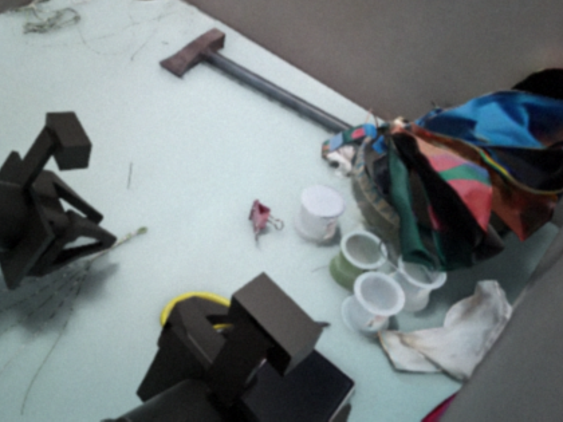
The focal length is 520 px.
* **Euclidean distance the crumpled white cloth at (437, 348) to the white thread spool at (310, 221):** 17.7 cm
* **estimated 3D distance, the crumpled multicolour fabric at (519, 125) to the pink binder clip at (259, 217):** 27.5 cm
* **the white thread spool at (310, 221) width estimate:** 4.0 cm
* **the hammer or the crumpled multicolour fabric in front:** the crumpled multicolour fabric
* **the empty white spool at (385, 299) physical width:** 3.8 cm
